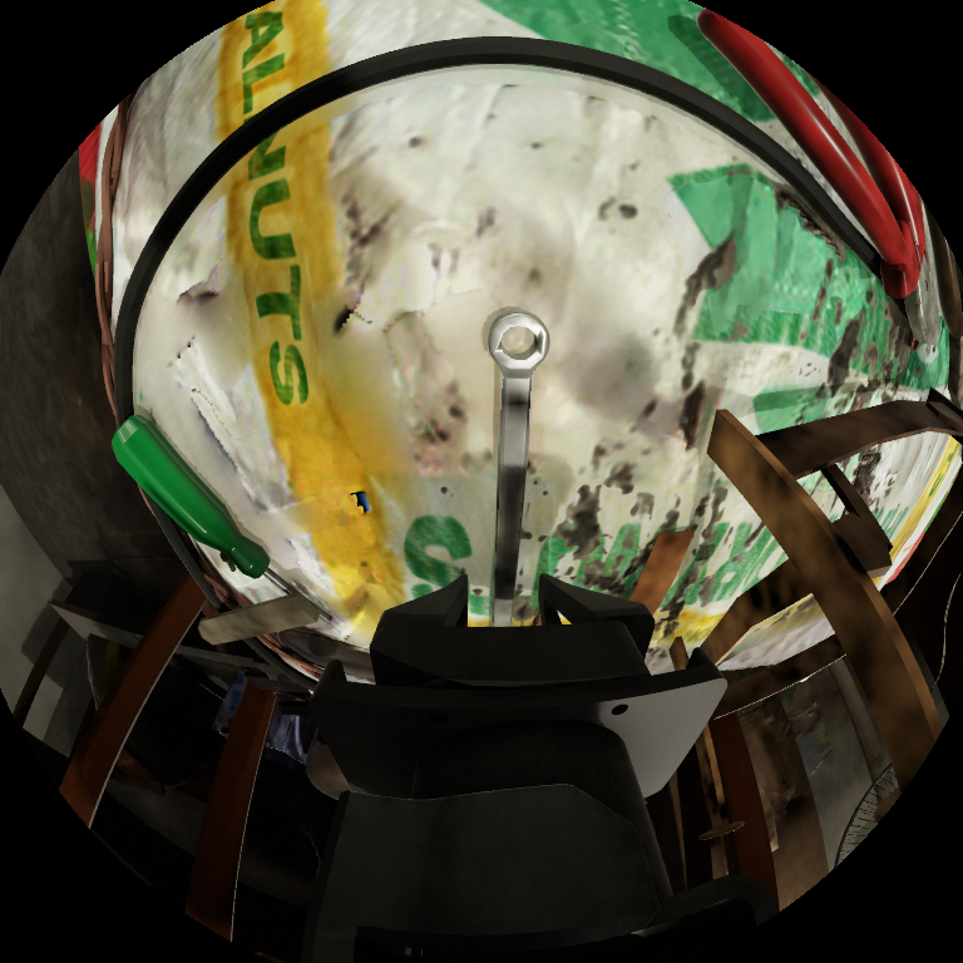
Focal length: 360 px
Question: Where's point (x=678, y=603) relative to the claw, left or right? Reply in plain English.
Answer: Right, as far as I can tell.

Question: how far is the hand from point (x=670, y=618) at the finger tips
Reply in plain English.
Answer: Estimated at 12.0 cm.

Question: What is the two-direction offset between the gripper axis and point (x=660, y=643)? Reply in plain English.
Answer: 11.6 cm right and 7.5 cm down in the tool frame.

Question: How far is point (x=660, y=643) beyond where the jaws currently end, along the gripper axis? Reply in plain English.
Answer: About 2.7 cm along the axis.

